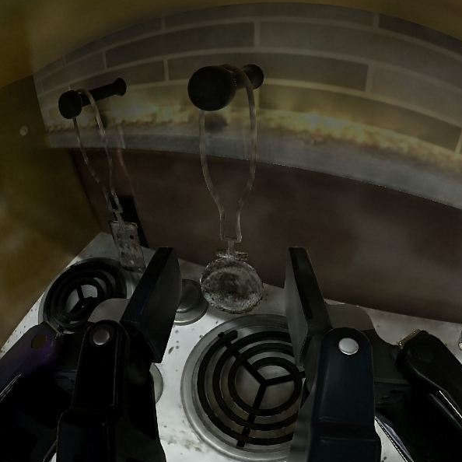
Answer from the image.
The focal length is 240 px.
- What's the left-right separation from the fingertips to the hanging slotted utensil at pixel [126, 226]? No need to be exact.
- Roughly 9 cm to the left for the hanging slotted utensil at pixel [126, 226].
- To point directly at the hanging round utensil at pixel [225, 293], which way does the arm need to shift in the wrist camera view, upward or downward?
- Needs to go down.
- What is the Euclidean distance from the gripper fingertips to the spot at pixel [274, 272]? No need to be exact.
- 15 cm away.
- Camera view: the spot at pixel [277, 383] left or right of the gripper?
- Easy: right.
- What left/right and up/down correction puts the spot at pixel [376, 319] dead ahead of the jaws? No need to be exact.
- Shift it 13 cm to the right and 12 cm down.
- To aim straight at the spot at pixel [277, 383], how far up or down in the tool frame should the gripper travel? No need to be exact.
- 12 cm down relative to the gripper axis.
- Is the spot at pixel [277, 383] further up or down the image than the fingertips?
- The spot at pixel [277, 383] is further down in the image.
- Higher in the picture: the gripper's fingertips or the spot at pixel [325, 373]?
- In the picture, the gripper's fingertips appear higher than the spot at pixel [325, 373].
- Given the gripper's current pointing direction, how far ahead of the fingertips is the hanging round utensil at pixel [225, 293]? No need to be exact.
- 5 cm ahead.
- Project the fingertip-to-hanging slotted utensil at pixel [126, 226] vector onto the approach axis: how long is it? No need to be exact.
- Something like 8 cm.
